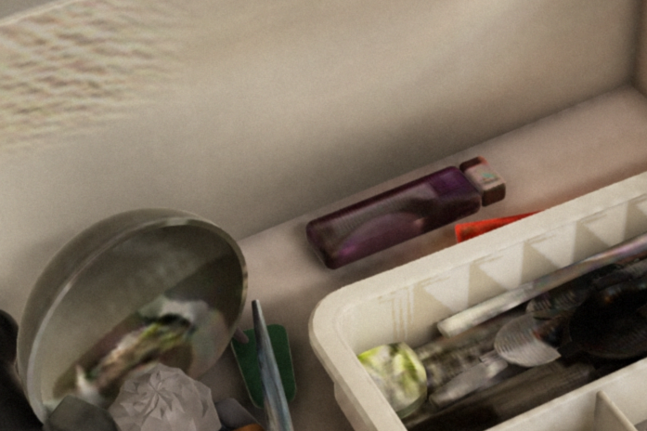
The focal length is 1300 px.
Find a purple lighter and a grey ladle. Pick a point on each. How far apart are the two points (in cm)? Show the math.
Purple lighter: pixel (364, 231), depth ≈ 47.9 cm
Grey ladle: pixel (151, 315), depth ≈ 44.4 cm
Offset across the image ≈ 7.9 cm
Depth offset = 47.9 − 44.4 = 3.5 cm
Total distance = √(offset across the image² + depth offset²) = √(7.9² + 3.5²) = 8.6 cm
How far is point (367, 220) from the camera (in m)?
0.48
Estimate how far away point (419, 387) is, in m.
0.40
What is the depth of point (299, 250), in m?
0.49
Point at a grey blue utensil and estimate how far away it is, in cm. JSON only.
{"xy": [281, 430], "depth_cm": 39.7}
